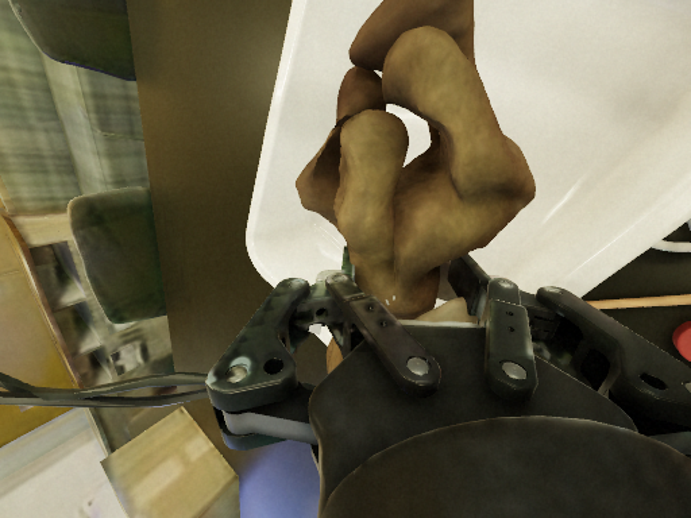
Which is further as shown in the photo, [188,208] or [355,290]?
[188,208]

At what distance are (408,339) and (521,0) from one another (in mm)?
272

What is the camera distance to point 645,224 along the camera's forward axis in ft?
0.426

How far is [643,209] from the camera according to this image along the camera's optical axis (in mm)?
131

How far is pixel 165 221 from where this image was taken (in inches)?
27.16

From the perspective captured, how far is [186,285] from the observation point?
0.729 meters

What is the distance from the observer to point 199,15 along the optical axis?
40.5 centimetres

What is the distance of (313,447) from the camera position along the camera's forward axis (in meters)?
0.074

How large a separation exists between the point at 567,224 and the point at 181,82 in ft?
2.001

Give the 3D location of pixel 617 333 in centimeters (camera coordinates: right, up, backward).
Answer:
(9.2, -2.5, -9.1)

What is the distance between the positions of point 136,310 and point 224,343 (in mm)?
372

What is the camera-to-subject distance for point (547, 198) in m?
0.227

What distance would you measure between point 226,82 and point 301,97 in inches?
10.18

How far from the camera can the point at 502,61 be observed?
0.710 feet

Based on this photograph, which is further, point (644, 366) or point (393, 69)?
point (393, 69)

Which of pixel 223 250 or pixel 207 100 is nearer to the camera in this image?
pixel 207 100

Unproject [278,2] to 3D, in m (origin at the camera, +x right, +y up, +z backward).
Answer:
(-0.080, 0.308, -0.321)
